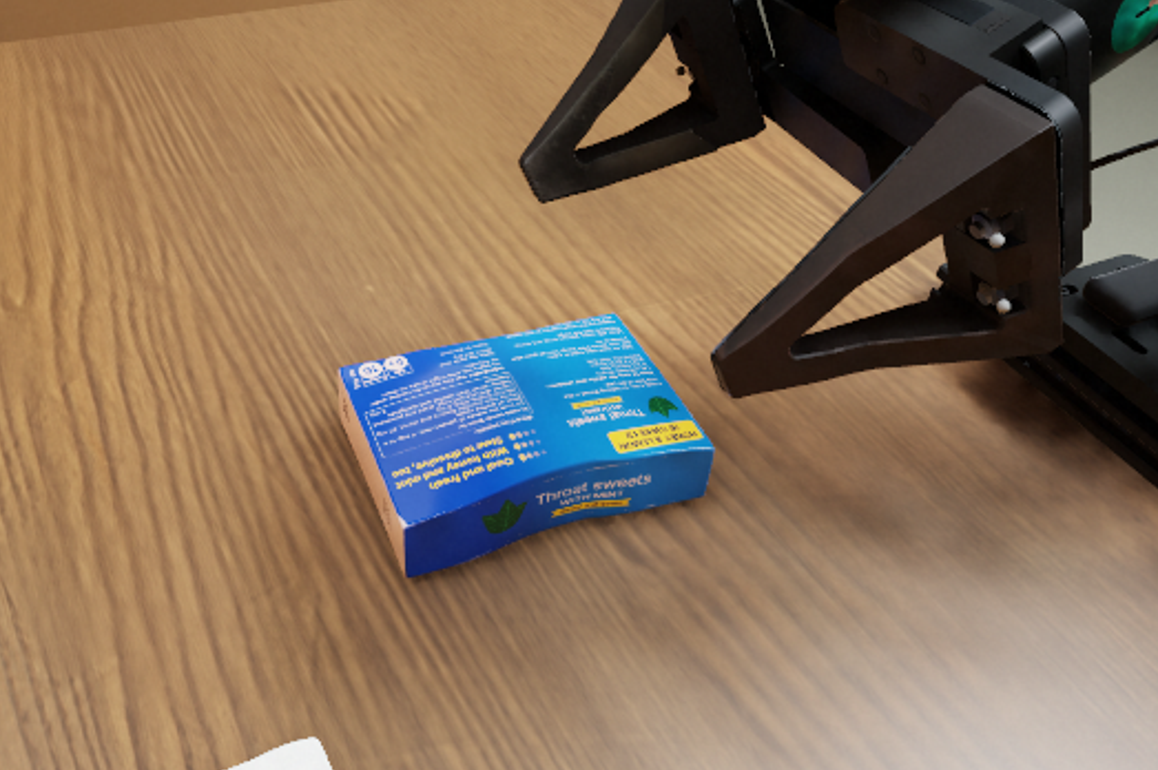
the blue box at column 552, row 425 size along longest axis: 113 mm
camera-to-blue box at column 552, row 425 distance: 386 mm
